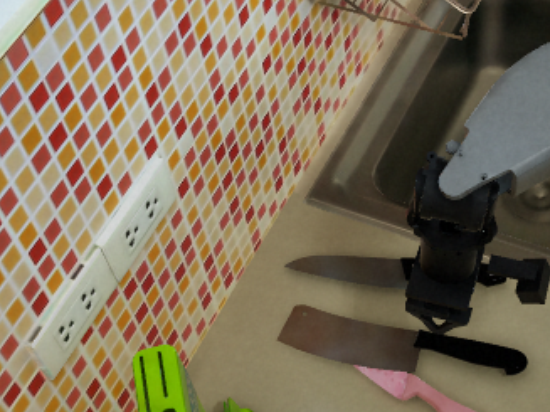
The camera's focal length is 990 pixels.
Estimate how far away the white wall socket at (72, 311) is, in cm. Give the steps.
True size ≈ 12.4 cm
Endpoints: (37, 364), (107, 260)
Size in the image = sqrt((107 - 37)^2 + (364 - 260)^2) = 125 px
Distance from the camera = focal length * true size / size in the image = 990 * 12.4 / 125 = 98.2 cm
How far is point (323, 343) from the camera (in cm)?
122.8
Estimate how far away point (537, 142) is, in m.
0.88
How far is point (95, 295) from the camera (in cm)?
97.6
